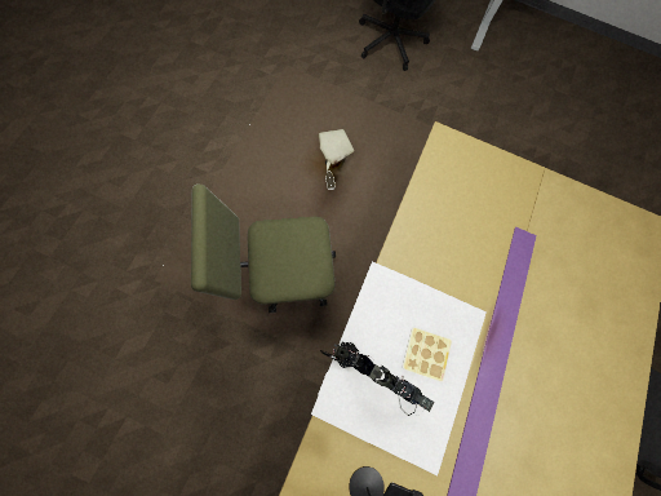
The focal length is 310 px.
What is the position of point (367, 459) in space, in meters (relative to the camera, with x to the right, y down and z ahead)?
(0.148, 0.850, 1.268)

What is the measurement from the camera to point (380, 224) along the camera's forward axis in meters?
2.325

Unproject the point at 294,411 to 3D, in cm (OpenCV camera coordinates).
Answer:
(-22.2, 102.0, 196.6)

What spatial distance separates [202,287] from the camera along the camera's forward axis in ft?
3.838

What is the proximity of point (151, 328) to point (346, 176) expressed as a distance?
171.0 cm

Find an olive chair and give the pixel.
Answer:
(298,258)

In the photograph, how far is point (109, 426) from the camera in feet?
6.171

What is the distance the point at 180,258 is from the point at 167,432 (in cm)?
106.7

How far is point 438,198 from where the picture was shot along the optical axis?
1589 millimetres

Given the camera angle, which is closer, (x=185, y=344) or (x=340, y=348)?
(x=340, y=348)

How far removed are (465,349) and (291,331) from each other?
1111mm

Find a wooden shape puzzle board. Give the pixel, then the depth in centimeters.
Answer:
(429,361), 135.6 centimeters

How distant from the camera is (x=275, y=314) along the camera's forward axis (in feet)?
6.924

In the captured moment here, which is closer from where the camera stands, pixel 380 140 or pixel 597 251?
pixel 597 251

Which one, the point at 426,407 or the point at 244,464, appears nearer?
the point at 426,407

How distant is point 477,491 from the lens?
4.119 feet

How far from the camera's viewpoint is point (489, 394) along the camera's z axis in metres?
1.353

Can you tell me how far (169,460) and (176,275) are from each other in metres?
1.104

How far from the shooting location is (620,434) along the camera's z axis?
135.3cm
